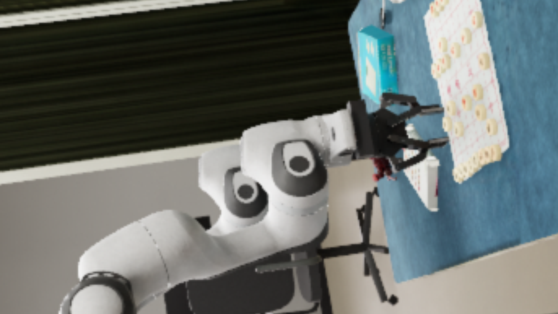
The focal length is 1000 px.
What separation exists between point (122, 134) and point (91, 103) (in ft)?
0.474

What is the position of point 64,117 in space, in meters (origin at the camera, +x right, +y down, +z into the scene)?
(-0.541, -0.098, 2.526)

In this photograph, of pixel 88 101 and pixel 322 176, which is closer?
pixel 322 176

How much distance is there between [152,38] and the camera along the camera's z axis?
2382 millimetres

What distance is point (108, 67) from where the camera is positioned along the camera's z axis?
7.955 feet

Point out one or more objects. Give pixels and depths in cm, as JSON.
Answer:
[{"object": "blue box", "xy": [371, 47], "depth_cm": 200.5}]

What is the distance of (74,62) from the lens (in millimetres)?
2392

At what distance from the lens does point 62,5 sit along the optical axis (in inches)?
87.40

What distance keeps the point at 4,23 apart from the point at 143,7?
0.312 metres

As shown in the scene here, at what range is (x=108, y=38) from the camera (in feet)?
7.723

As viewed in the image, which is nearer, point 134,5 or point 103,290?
point 103,290

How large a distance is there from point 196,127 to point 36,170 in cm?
43.4

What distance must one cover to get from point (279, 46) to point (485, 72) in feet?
3.463

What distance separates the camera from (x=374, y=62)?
1996mm

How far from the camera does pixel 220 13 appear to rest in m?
2.367

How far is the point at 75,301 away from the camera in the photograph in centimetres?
132.3

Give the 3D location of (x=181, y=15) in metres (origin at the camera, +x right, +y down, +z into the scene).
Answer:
(-0.228, -0.330, 2.346)

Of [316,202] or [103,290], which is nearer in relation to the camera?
[103,290]
